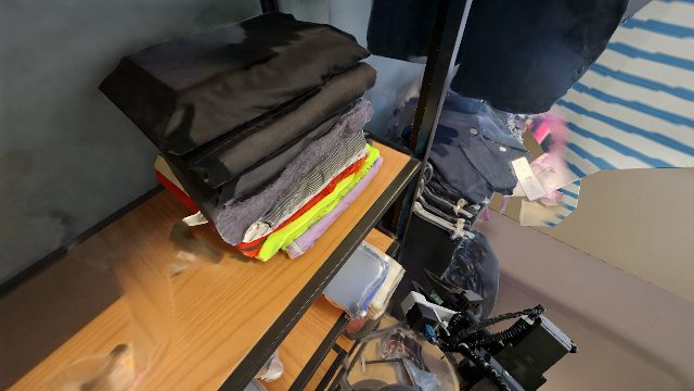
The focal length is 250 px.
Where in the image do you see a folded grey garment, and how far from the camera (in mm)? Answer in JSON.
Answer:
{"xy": [225, 224], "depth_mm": 244}

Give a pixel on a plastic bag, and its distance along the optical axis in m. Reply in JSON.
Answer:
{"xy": [420, 375], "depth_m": 1.095}

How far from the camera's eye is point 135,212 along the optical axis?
1.319 feet

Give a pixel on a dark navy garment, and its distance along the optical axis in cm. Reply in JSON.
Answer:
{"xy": [463, 146], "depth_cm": 64.7}

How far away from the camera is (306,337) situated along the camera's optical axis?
0.551 metres

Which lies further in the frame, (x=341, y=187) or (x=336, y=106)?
(x=341, y=187)

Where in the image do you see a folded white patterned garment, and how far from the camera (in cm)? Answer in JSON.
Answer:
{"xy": [254, 231], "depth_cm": 30.0}

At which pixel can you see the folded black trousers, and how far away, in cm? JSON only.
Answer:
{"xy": [217, 96], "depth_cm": 23.3}

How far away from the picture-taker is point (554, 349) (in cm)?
30.5

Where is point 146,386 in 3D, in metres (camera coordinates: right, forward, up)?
(-0.206, 0.261, -0.196)

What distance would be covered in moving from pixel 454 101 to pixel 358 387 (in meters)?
1.333

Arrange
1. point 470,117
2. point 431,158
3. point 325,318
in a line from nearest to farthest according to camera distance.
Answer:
point 325,318 → point 431,158 → point 470,117

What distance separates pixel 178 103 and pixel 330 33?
0.697ft

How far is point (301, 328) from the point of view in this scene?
561 mm

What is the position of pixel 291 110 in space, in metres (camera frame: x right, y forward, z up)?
(-0.059, 0.266, 0.089)

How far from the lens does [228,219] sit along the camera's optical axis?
246 millimetres

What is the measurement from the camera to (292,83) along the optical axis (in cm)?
26.3

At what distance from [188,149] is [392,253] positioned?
21.69 inches

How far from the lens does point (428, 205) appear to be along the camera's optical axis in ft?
2.208

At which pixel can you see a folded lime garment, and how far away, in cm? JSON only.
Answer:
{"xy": [275, 240], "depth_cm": 33.0}

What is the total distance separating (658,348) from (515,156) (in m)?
1.569

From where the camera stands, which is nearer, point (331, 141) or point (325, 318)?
point (331, 141)

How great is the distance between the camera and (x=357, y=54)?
12.36 inches
